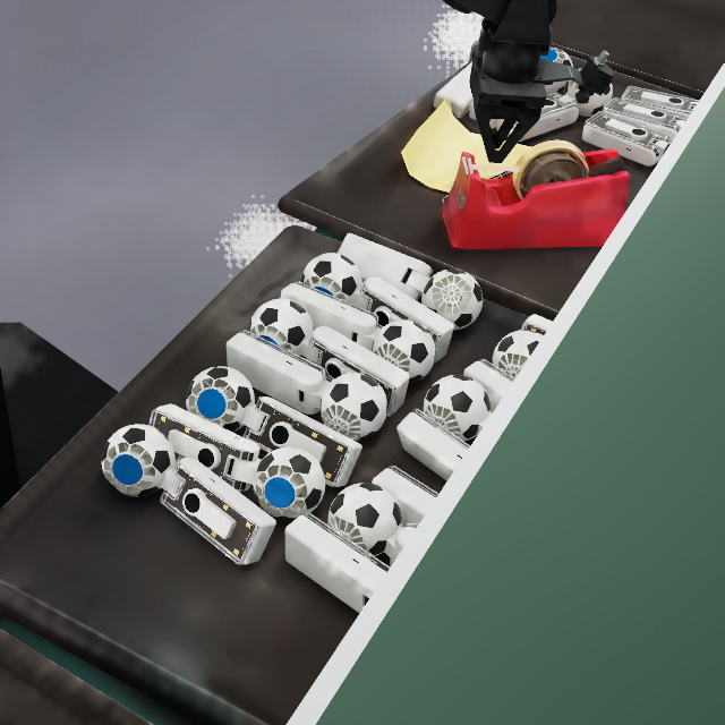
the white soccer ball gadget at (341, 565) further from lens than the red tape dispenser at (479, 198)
Nope.
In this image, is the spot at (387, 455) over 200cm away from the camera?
Nope.
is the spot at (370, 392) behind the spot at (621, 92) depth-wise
Nope.
